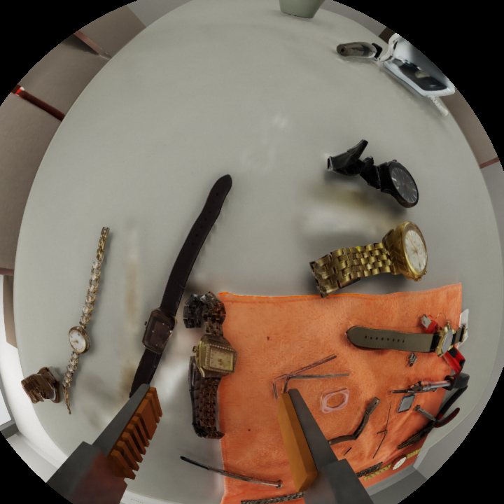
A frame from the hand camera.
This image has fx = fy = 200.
Q1. you're the gripper. is the leather strap watch seen at (374, 339) less than 6 cm from your fingertips? Write 1 for yes and 0 for no.
A1. 0

Q2. to reach the point at (332, 420) do the jaws go right? Write 1 for yes and 0 for no.
A2. 1

Q3. Report the horizontal and vertical correction that brings the gripper in line with the black watch seen at (388, 181).
A3. right by 13.4 cm, up by 12.3 cm

Q4. Is the gap between the fingertips and the dark strap watch seen at (160, 323) smaller than 5 cm? Write 1 for yes and 0 for no.
A4. 0

Q5. How far apart sideways are the gripper tips and the small screwdriver seen at (273, 483), and in what direction?
A5. right by 4.2 cm

Q6. How far must the fingertips go to be at the big gold watch seen at (409, 249)?
A6. ~15.7 cm

Q7. how far the gold chain watch seen at (82, 345) from gripper fingers
A7. ~12.5 cm

Q8. Compared with the jaws, is the point at (420, 386) on the left or the right?
A8. right

